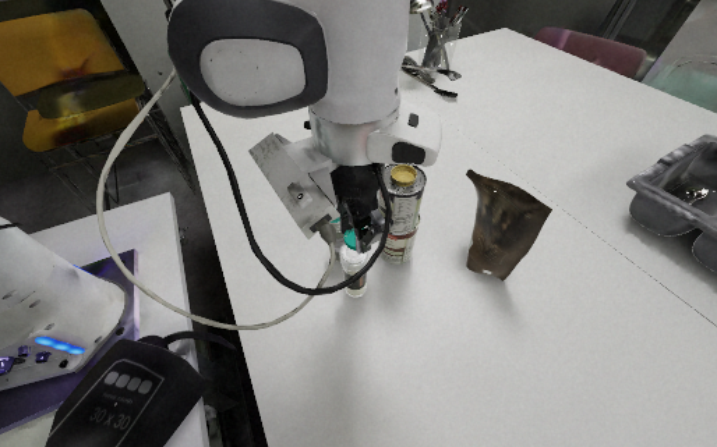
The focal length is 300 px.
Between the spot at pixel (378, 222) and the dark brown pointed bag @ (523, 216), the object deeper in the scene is the dark brown pointed bag @ (523, 216).
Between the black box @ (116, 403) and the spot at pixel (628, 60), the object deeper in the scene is the spot at pixel (628, 60).
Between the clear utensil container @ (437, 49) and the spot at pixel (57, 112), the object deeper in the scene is the spot at pixel (57, 112).
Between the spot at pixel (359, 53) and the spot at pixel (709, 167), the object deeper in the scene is the spot at pixel (709, 167).
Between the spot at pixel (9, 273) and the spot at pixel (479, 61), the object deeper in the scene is the spot at pixel (479, 61).
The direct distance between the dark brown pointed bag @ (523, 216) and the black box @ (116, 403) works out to 25.0 inches.
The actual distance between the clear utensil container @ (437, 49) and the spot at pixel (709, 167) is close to 31.8 inches.
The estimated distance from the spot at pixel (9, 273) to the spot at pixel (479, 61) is 57.1 inches.
